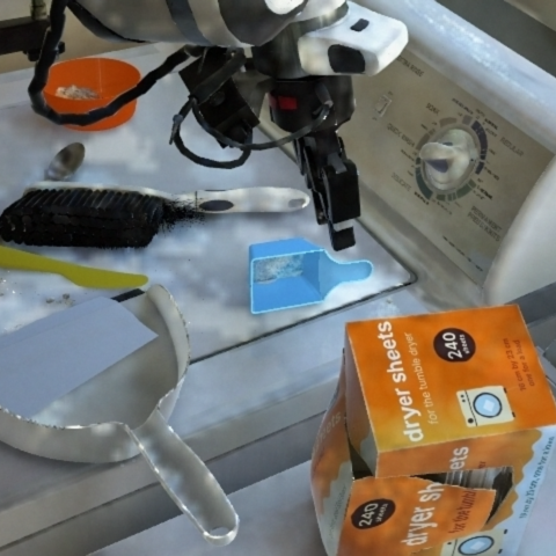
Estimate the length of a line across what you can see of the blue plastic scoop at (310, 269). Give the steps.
True span: about 12.0 cm
Edge pixels: (249, 279), (369, 261)
Apparent span = sqrt((369 - 249)^2 + (279 - 261)^2) = 121 px
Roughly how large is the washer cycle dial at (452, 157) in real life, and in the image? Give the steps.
True span: about 5.9 cm
Edge pixels: (426, 171), (475, 146)
Apparent span = sqrt((475 - 426)^2 + (171 - 146)^2) = 55 px
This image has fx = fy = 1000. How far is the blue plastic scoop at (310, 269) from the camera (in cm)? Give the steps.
Depth = focal length * true span / apparent span = 1000 * 12.0 / 121 = 99.2 cm
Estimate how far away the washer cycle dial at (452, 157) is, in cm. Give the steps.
Depth = focal length * true span / apparent span = 1000 * 5.9 / 55 = 107.3 cm
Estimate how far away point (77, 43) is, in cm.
139.3
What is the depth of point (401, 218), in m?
1.070
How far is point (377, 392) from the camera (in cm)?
64.4
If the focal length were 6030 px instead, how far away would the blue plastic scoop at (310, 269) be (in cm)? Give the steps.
Depth = focal length * true span / apparent span = 6030 * 12.0 / 121 = 598.0 cm
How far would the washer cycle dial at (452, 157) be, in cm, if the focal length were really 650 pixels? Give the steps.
Depth = focal length * true span / apparent span = 650 * 5.9 / 55 = 69.7 cm
